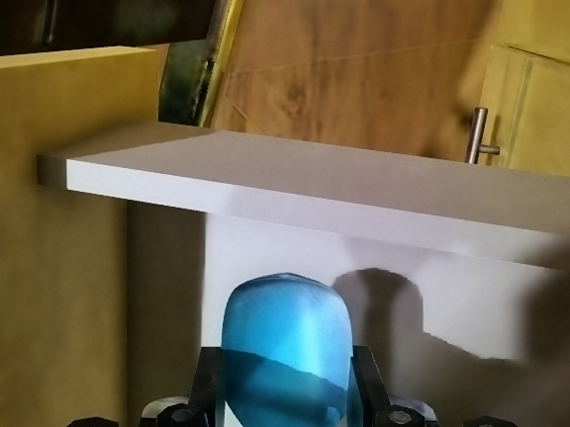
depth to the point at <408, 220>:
14.7 cm.
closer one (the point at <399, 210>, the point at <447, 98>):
The point at <399, 210>.
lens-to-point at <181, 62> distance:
88.2 cm.
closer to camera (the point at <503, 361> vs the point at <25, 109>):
The point at <25, 109>.
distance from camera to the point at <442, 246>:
14.7 cm.
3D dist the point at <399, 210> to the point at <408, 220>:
0.4 cm.
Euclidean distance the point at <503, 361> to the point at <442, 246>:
9.1 cm.
